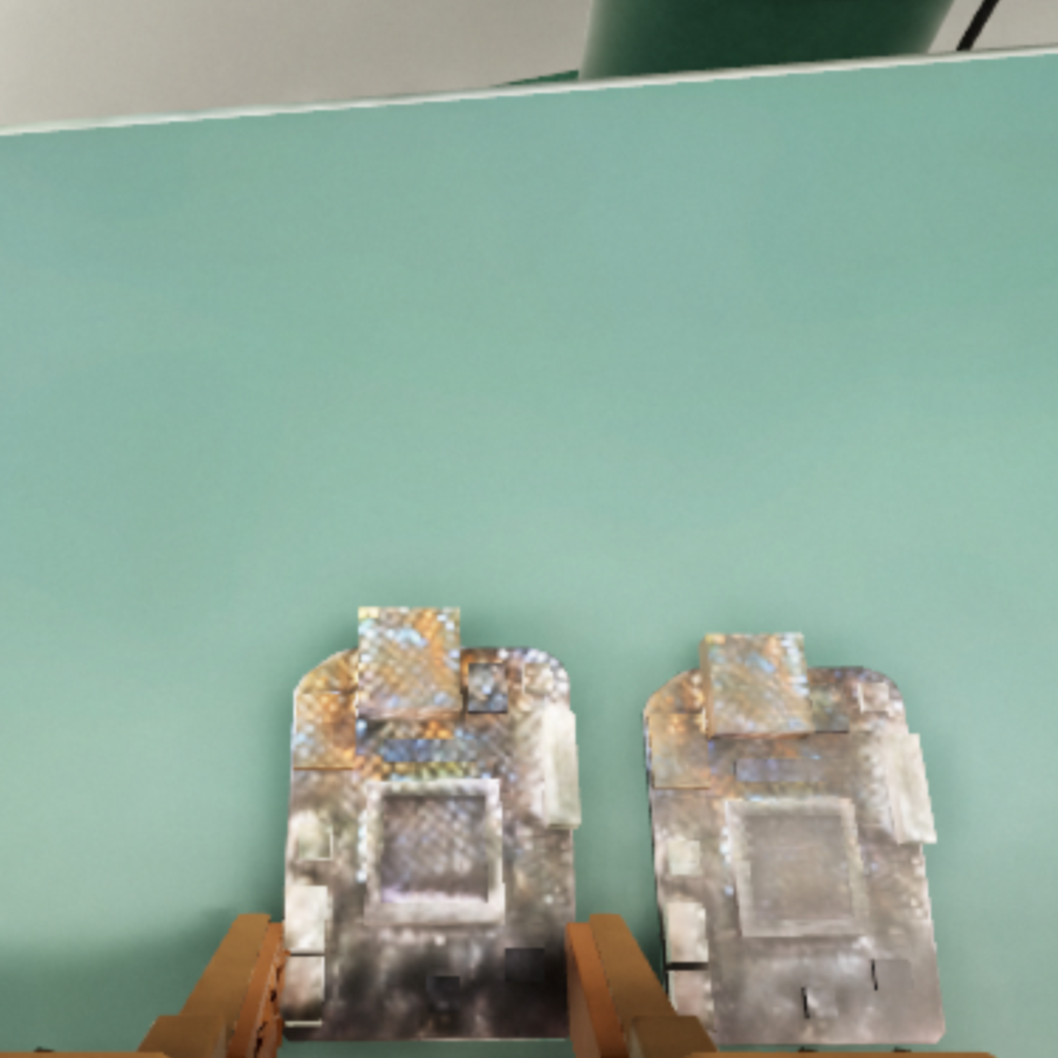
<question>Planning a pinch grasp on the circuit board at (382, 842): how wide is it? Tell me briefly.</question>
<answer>Maybe 0.039 m.</answer>
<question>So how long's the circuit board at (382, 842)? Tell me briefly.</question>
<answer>Best guess, 0.055 m.</answer>
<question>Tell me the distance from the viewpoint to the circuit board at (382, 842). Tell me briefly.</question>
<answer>Roughly 0.165 m.</answer>
